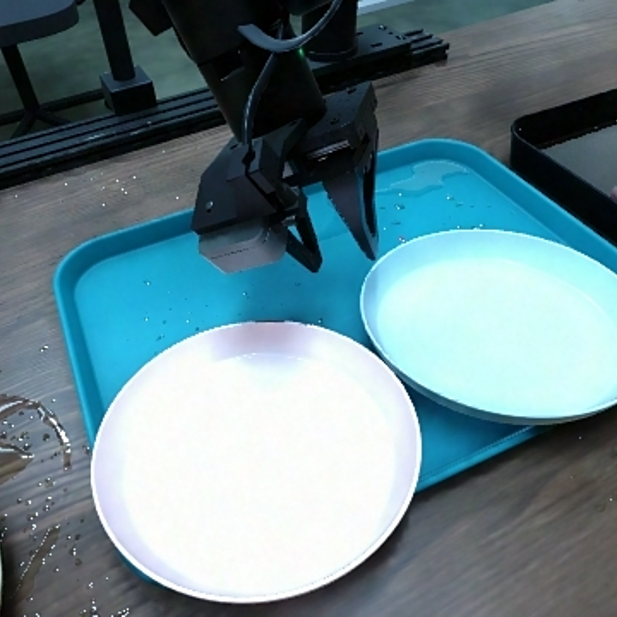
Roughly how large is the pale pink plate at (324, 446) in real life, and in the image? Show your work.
Actual span ≈ 18.3 cm
Edge pixels: (91, 461), (421, 461)
Span in the image = 421 - 91 = 330 px
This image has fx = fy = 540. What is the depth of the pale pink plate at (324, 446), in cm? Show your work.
Distance from the camera = focal length × actual span / span in the image = 540 × 18.3 / 330 = 29.9 cm
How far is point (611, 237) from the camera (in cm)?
44.6
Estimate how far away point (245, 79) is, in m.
0.289
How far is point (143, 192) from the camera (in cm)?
53.1
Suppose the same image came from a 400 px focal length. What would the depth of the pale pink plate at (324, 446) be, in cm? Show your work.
Distance from the camera = focal length × actual span / span in the image = 400 × 18.3 / 330 = 22.2 cm
